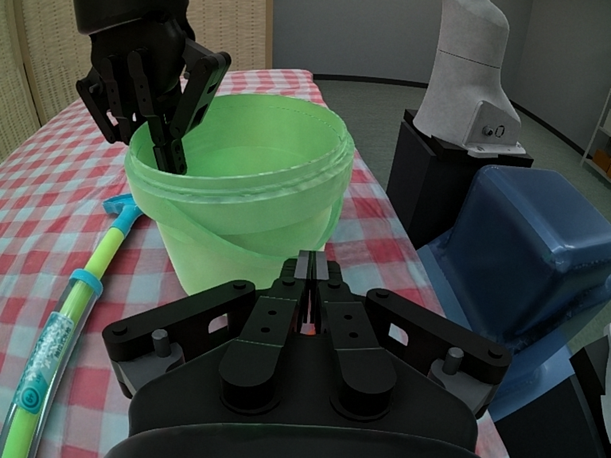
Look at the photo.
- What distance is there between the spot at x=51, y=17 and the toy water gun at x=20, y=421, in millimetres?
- 1216 millimetres
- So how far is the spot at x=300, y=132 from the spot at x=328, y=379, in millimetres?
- 203 millimetres
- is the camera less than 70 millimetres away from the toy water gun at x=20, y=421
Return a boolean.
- false
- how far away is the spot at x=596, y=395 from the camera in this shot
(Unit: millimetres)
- 139 millimetres
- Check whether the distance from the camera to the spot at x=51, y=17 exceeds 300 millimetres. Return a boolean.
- true
